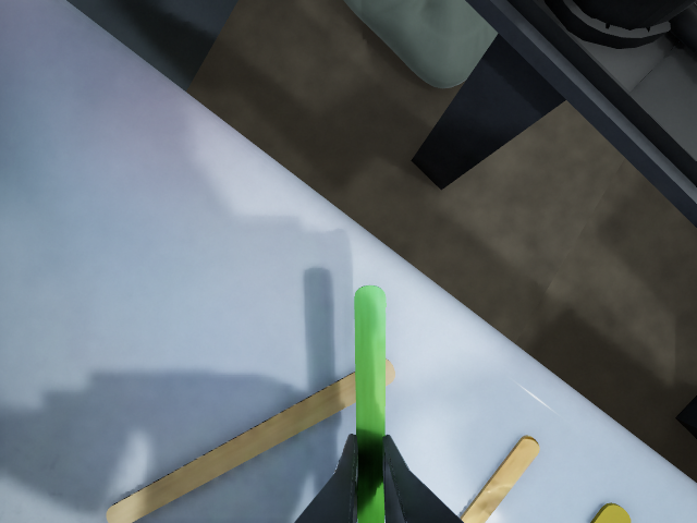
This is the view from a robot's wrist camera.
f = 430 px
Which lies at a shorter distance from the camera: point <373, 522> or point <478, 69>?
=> Point <373, 522>.
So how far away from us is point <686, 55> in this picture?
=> 17.8 centimeters.
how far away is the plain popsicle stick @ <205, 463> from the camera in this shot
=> 18.7 centimeters.
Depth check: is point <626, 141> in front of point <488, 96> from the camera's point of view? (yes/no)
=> Yes.
